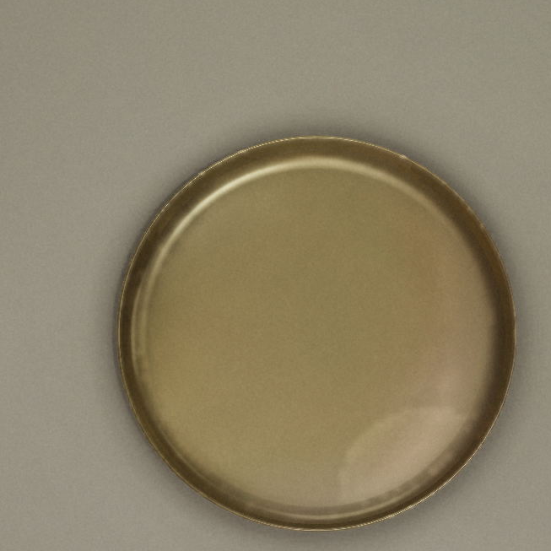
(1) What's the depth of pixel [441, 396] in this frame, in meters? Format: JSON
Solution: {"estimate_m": 0.357}
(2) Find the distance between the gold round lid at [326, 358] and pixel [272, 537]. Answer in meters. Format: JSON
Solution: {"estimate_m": 0.031}
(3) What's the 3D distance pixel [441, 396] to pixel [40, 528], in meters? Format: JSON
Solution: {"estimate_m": 0.070}
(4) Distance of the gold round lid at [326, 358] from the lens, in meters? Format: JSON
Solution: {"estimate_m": 0.358}
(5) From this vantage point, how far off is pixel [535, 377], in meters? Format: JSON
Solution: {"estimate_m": 0.358}
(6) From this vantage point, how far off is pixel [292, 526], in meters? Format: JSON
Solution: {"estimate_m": 0.351}
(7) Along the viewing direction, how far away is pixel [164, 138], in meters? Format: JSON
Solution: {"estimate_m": 0.366}
